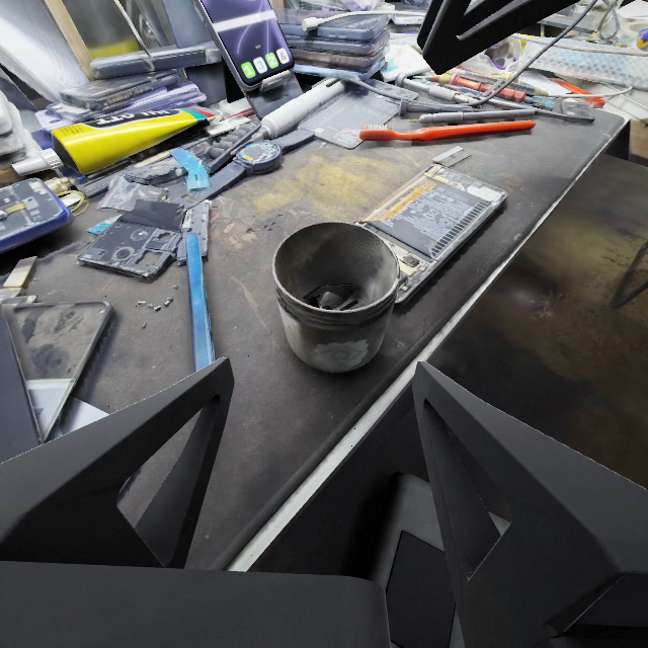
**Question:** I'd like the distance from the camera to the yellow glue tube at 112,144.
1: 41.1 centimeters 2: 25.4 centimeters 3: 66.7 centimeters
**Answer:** 2

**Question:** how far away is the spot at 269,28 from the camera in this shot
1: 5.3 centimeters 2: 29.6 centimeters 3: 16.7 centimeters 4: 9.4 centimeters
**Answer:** 2

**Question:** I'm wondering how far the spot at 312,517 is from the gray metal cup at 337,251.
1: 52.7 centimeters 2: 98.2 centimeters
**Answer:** 2

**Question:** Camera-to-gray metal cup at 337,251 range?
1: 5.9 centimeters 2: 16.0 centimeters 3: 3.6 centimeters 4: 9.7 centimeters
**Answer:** 2

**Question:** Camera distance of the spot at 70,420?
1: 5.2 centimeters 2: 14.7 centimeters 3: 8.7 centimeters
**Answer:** 2

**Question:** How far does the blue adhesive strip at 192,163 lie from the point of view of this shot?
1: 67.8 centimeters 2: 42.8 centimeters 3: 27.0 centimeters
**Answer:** 3

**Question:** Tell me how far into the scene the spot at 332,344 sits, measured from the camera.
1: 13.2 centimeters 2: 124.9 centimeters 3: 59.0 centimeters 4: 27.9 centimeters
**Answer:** 1

